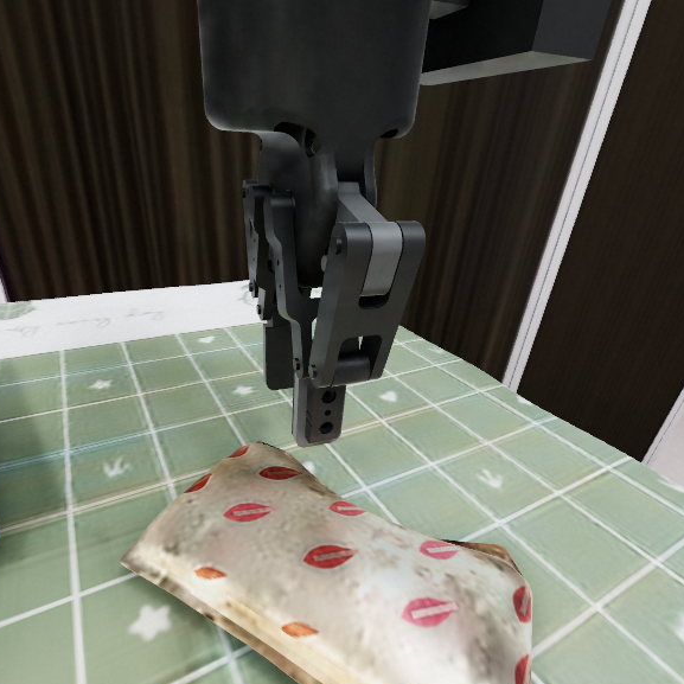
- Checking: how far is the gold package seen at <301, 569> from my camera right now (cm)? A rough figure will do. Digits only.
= 15
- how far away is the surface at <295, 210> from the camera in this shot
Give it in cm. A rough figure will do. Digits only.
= 15
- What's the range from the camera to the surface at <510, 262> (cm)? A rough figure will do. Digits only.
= 88
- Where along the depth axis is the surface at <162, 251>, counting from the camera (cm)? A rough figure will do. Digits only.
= 68
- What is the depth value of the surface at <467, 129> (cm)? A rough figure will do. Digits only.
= 72
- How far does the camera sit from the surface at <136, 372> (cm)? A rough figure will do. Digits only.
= 32
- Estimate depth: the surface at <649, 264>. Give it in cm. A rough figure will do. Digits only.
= 97
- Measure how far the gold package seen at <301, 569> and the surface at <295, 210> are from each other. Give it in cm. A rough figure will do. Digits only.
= 13
